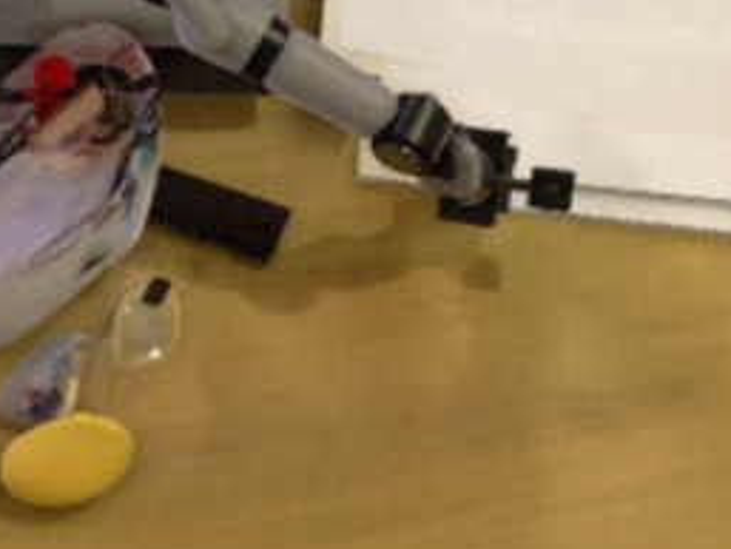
Query: Need depth of the black phone near <257, 231> from the camera. Answer in cm. Leave out the unit.
Result: 149
Query: Need depth of the yellow rounded toy near <38, 465> from the camera. Answer in cm. Leave out the unit.
Result: 125
Query: Need depth of the spot at pixel <356, 169> from the camera. Answer in cm. Leave out the unit.
Result: 156
Query: Need depth of the small grey wedge near <38, 393> from the camera. Answer in cm. Leave out the unit.
Result: 132
Query: Need depth of the spot at pixel <533, 29> from the camera. Answer in cm. Leave out the unit.
Result: 169
